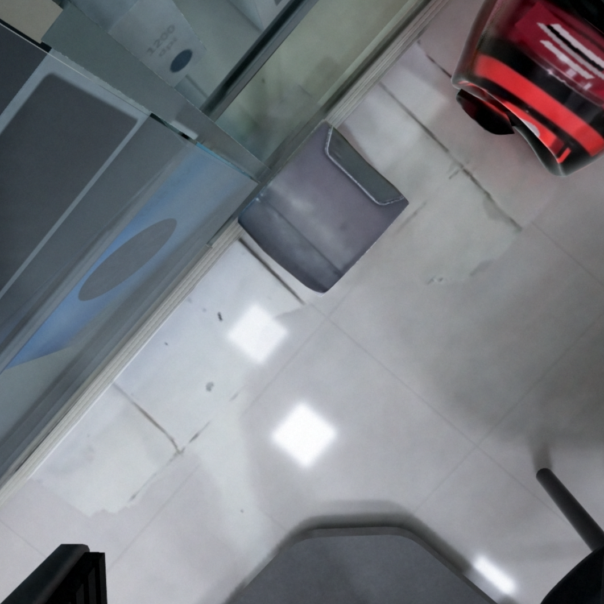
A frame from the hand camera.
1. At what distance from the camera does the grey box at x=297, y=207 appear? I need it in cm.
71.4cm.
2. Depth estimate for pixel x=317, y=208, please. I need it in cm.
71.1cm.
3. What distance is pixel x=493, y=39 from the camera at? I need it in cm.
62.7cm.
4. Going by depth from the camera, is pixel x=258, y=219 the nearer one relative to pixel x=562, y=85? True or false?
False.
5. Along the optical axis, what's the offset from pixel x=65, y=556 to pixel x=27, y=453? I need it in cm.
72.6cm.
